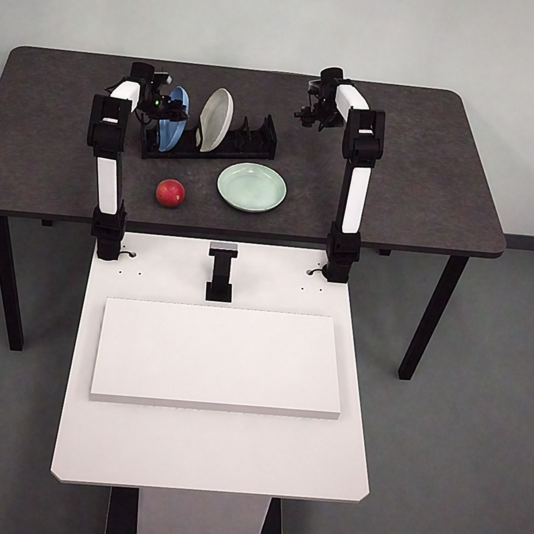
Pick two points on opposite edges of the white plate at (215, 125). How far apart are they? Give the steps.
Physical size ≈ 19.3 cm
Endpoints: (204, 151), (225, 89)
Size in the image = √((225 - 204)² + (151 - 89)²) = 65 px
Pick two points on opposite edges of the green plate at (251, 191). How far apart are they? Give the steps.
Physical size ≈ 19.7 cm
Endpoints: (218, 187), (286, 187)
Size in the image = 286 - 218 = 68 px
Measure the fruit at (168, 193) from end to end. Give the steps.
Physical size ≈ 7.7 cm
Endpoints: (156, 193), (184, 193)
Size in the image = 184 - 156 = 28 px
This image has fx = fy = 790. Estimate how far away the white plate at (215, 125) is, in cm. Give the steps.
Distance = focal length × physical size / size in the image = 790 × 19.3 / 65 = 234.6 cm
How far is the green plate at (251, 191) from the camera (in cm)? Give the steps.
Distance = focal length × physical size / size in the image = 790 × 19.7 / 68 = 228.9 cm
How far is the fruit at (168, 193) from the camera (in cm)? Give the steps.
Distance = focal length × physical size / size in the image = 790 × 7.7 / 28 = 217.2 cm
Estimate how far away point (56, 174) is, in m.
2.242
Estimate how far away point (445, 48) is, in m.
2.654
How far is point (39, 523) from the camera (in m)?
2.306
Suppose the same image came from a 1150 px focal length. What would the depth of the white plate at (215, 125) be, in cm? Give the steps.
Distance = focal length × physical size / size in the image = 1150 × 19.3 / 65 = 341.5 cm
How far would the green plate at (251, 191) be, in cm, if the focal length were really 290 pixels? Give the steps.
Distance = focal length × physical size / size in the image = 290 × 19.7 / 68 = 84.0 cm
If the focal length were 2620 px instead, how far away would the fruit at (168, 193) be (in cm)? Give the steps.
Distance = focal length × physical size / size in the image = 2620 × 7.7 / 28 = 720.5 cm
